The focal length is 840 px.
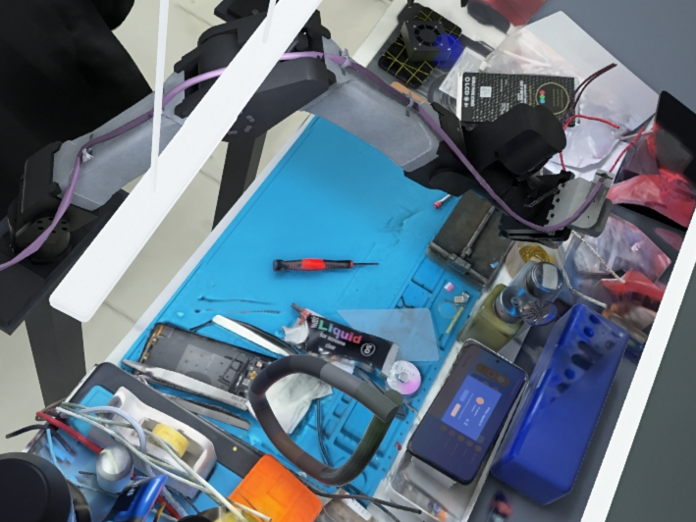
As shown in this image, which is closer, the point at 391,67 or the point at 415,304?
the point at 415,304

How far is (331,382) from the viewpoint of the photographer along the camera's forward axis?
29.37 inches

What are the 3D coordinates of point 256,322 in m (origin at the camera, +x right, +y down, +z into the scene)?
(-0.111, 0.075, 1.041)

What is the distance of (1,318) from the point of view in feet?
3.147

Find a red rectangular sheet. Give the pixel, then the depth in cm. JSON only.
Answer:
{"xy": [489, 1], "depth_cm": 141.4}

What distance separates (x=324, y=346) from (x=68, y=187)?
34.8 cm

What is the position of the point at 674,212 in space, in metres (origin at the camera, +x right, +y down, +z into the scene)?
(0.451, -0.067, 1.143)

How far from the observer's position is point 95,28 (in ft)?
5.343

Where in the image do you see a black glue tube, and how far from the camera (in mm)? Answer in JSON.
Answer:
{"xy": [345, 342], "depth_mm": 1033}

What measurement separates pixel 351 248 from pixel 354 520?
35.8cm

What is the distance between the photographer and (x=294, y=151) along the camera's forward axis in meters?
1.175

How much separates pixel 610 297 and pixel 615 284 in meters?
0.021

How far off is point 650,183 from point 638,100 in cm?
28.1

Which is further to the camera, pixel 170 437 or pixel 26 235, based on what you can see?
pixel 26 235

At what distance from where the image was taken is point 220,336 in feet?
3.352

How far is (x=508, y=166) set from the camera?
36.53 inches

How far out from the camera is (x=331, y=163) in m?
1.180

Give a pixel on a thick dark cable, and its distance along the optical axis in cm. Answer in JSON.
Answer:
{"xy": [271, 373], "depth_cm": 80.2}

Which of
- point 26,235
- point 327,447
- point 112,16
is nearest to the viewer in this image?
point 26,235

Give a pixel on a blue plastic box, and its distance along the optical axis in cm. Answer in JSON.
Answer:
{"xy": [580, 339], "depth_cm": 105.1}

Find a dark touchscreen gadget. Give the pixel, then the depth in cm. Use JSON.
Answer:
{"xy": [462, 420], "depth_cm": 97.7}

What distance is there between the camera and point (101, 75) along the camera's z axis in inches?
62.03
